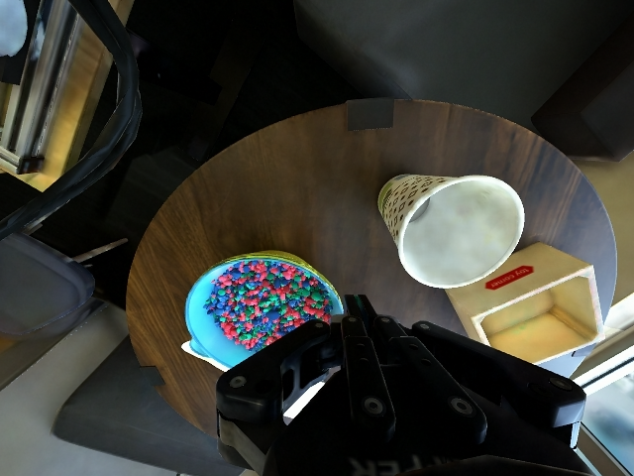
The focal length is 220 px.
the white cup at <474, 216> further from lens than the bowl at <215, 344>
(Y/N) N.
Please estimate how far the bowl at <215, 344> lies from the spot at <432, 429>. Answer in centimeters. About 27.2 centimeters.
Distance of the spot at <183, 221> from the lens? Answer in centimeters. It's roughly 27.0 centimeters from the lens.
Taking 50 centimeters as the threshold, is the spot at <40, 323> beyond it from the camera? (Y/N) Y.
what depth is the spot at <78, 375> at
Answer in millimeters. The spot at <78, 375> sits about 1241 millimeters away.
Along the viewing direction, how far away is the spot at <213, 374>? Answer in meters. Approximately 0.386 meters.
